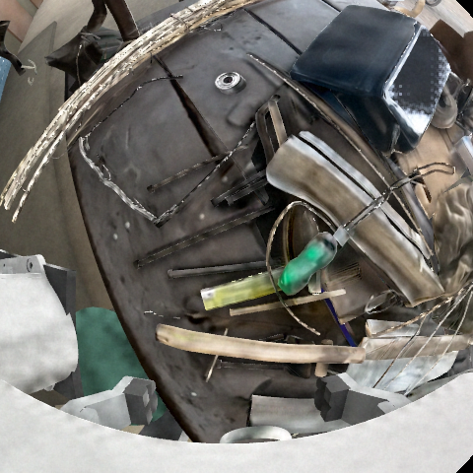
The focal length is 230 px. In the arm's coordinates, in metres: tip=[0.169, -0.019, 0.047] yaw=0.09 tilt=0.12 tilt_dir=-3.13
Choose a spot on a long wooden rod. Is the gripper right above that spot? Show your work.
Long wooden rod: at (228, 350)
Spot straight below the gripper: (243, 347)
Gap right in the picture ≈ -0.010 m
Gap up in the picture ≈ -0.002 m
Picture right, in the arm's axes = (cos(yaw), sin(yaw)) = (cos(0.09), sin(0.09)) = (0.996, 0.090)
Picture up, in the arm's axes = (-sin(yaw), cos(yaw)) = (-0.090, 0.996)
Move = gap right * picture right + gap up * picture up = -0.010 * (0.996, 0.090) + (-0.002) * (-0.090, 0.996) = (-0.010, -0.003) m
Goal = tip + move = (0.169, -0.019) + (-0.010, -0.003) = (0.159, -0.022) m
Distance to move = sqrt((-0.010)^2 + (-0.003)^2) = 0.010 m
Lined up (within 0.02 m)? 0.010 < 0.02, so yes
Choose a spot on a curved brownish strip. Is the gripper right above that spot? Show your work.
Curved brownish strip: at (304, 165)
Spot straight below the gripper: (243, 347)
Gap right in the picture ≈ 0.046 m
Gap up in the picture ≈ 0.135 m
Picture right, in the arm's axes = (cos(yaw), sin(yaw)) = (cos(0.09), sin(0.09)) = (0.996, 0.090)
Picture up, in the arm's axes = (-sin(yaw), cos(yaw)) = (-0.090, 0.996)
Move = gap right * picture right + gap up * picture up = 0.046 * (0.996, 0.090) + 0.135 * (-0.090, 0.996) = (0.034, 0.139) m
Goal = tip + move = (0.169, -0.019) + (0.034, 0.139) = (0.203, 0.120) m
Distance to move = sqrt(0.034^2 + 0.139^2) = 0.143 m
Lined up (within 0.02 m)? 0.143 >= 0.02, so no
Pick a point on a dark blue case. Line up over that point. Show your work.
Dark blue case: at (375, 35)
Spot straight below the gripper: (243, 347)
Gap right in the picture ≈ 0.158 m
Gap up in the picture ≈ 0.305 m
Picture right, in the arm's axes = (cos(yaw), sin(yaw)) = (cos(0.09), sin(0.09)) = (0.996, 0.090)
Picture up, in the arm's axes = (-sin(yaw), cos(yaw)) = (-0.090, 0.996)
Move = gap right * picture right + gap up * picture up = 0.158 * (0.996, 0.090) + 0.305 * (-0.090, 0.996) = (0.130, 0.318) m
Goal = tip + move = (0.169, -0.019) + (0.130, 0.318) = (0.299, 0.299) m
Distance to move = sqrt(0.130^2 + 0.318^2) = 0.344 m
Lined up before moving (within 0.02 m)? 0.344 >= 0.02, so no
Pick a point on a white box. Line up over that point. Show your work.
White box: at (469, 152)
Spot straight below the gripper: (243, 347)
Gap right in the picture ≈ 0.273 m
Gap up in the picture ≈ 0.179 m
Picture right, in the arm's axes = (cos(yaw), sin(yaw)) = (cos(0.09), sin(0.09)) = (0.996, 0.090)
Picture up, in the arm's axes = (-sin(yaw), cos(yaw)) = (-0.090, 0.996)
Move = gap right * picture right + gap up * picture up = 0.273 * (0.996, 0.090) + 0.179 * (-0.090, 0.996) = (0.256, 0.203) m
Goal = tip + move = (0.169, -0.019) + (0.256, 0.203) = (0.425, 0.184) m
Distance to move = sqrt(0.256^2 + 0.203^2) = 0.327 m
Lined up before moving (within 0.02 m)? 0.327 >= 0.02, so no
